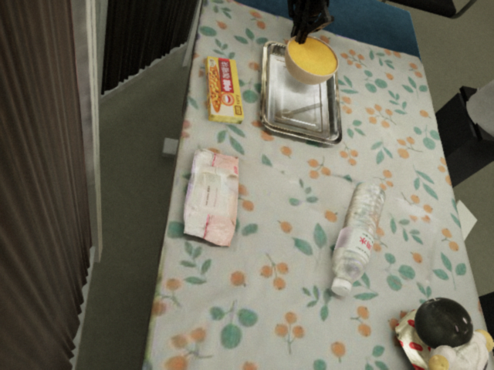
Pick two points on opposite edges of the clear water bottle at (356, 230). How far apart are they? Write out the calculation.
Real size ≈ 5.6 cm
Opposite edges: (342, 226), (374, 237)
Size in pixels = √((374 − 342)² + (237 − 226)²) = 34 px
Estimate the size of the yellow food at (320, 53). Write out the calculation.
Real size ≈ 7.6 cm
Opposite edges: (304, 45), (336, 61)
Size in pixels = √((336 − 304)² + (61 − 45)²) = 36 px
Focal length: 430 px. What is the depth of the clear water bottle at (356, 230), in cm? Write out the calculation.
Depth = focal length × real size / size in pixels = 430 × 5.6 / 34 = 70.8 cm
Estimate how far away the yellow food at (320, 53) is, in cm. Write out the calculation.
Depth = focal length × real size / size in pixels = 430 × 7.6 / 36 = 90.8 cm
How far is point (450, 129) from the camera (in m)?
1.121
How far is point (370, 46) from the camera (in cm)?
108.7
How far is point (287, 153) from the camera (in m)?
0.834
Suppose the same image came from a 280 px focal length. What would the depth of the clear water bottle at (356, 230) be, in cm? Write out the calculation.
Depth = focal length × real size / size in pixels = 280 × 5.6 / 34 = 46.1 cm
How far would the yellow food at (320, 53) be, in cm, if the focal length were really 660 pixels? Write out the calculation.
Depth = focal length × real size / size in pixels = 660 × 7.6 / 36 = 139.3 cm
